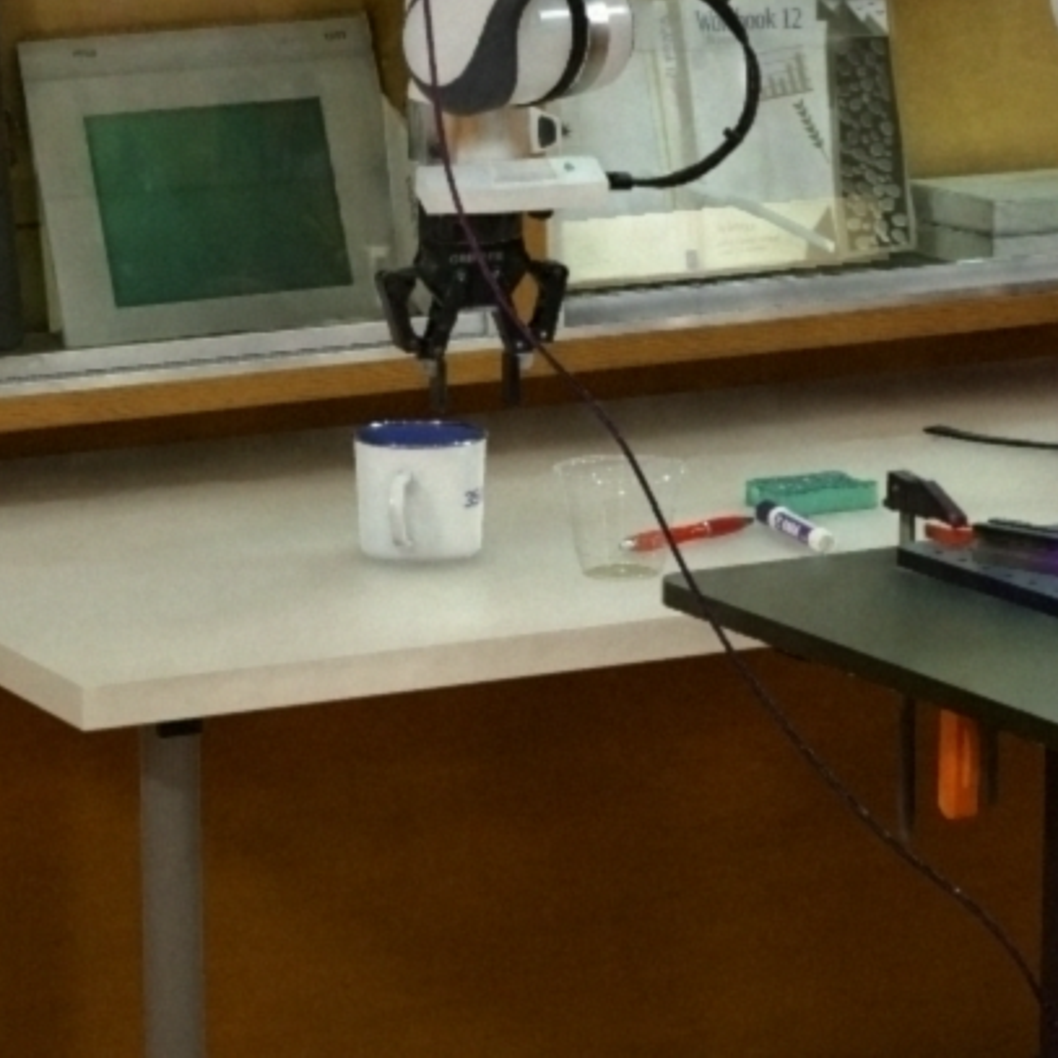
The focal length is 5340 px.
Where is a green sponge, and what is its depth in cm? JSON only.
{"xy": [796, 492], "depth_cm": 397.7}
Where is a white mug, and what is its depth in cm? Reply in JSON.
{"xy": [417, 500], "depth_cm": 381.6}
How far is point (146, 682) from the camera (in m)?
3.485
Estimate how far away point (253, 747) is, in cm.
442.0
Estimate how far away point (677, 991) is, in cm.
464.0
